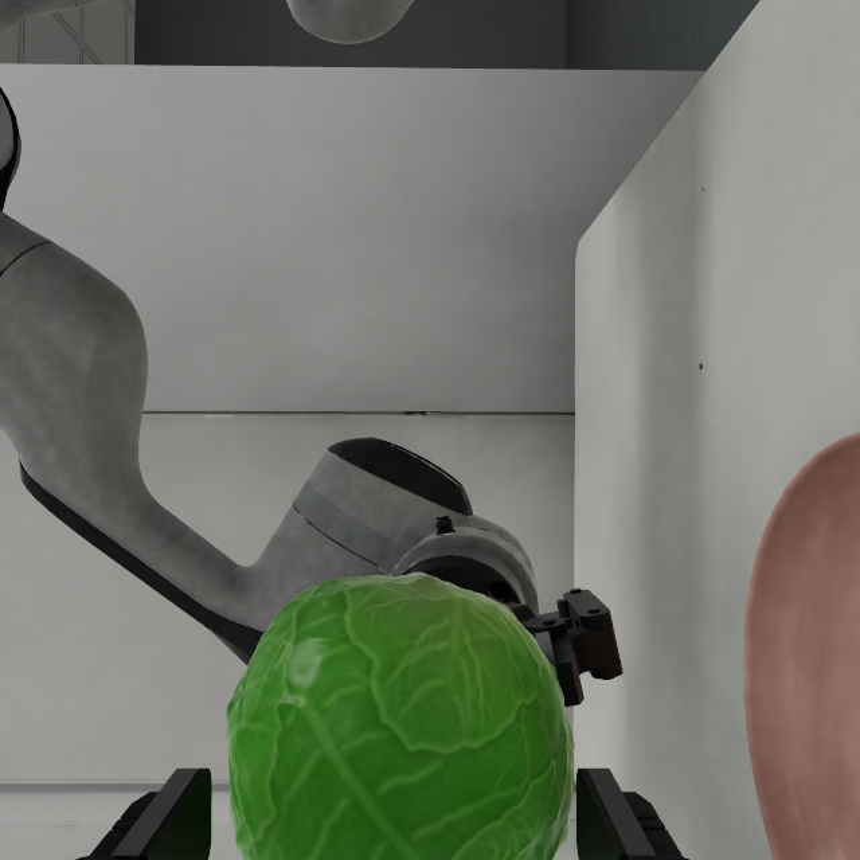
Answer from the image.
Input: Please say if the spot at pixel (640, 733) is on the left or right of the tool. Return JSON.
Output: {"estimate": "right"}
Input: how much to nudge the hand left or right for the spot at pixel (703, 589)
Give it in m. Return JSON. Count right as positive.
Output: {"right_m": 0.173}
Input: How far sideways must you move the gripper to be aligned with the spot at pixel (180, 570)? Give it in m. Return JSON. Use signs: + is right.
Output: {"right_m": -0.151}
